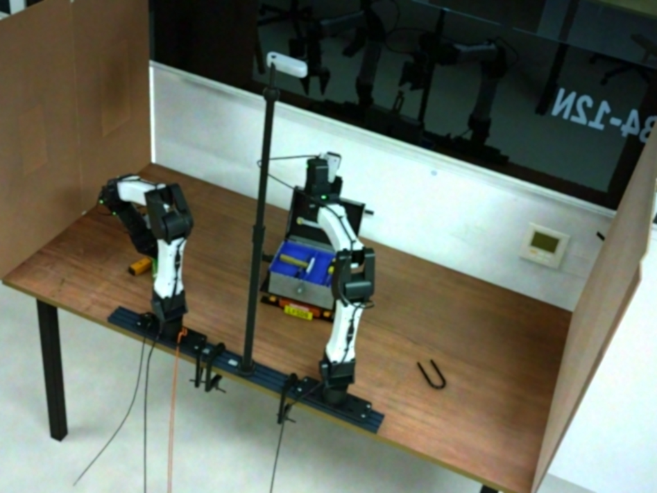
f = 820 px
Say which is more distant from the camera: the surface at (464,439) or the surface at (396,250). surface at (396,250)
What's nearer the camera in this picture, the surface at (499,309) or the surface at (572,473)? surface at (499,309)
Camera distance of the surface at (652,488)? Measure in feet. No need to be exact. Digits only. 10
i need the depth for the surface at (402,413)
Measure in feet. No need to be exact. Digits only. 7
